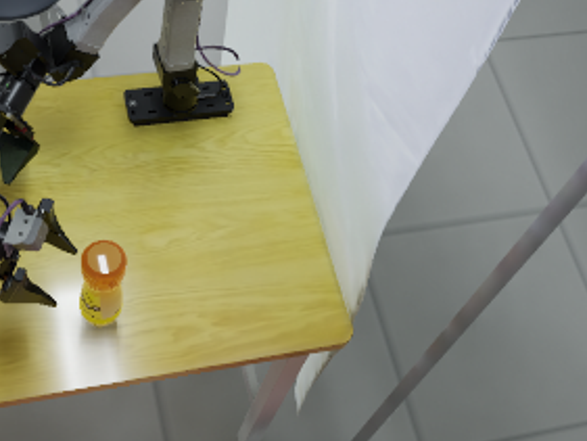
the drink bottle @ x=97, y=299-point x=544, y=375 closer to camera ... the drink bottle @ x=97, y=299
camera depth of point x=285, y=172 ... 1.84 meters
sensor-to-point x=462, y=375 distance ... 2.54 meters
closer one (point x=17, y=34, point x=416, y=308) ... point x=17, y=34
point x=537, y=115 depth estimate ... 3.00 meters
Euclidean the drink bottle @ x=97, y=299–point x=585, y=295 ... 1.64 meters
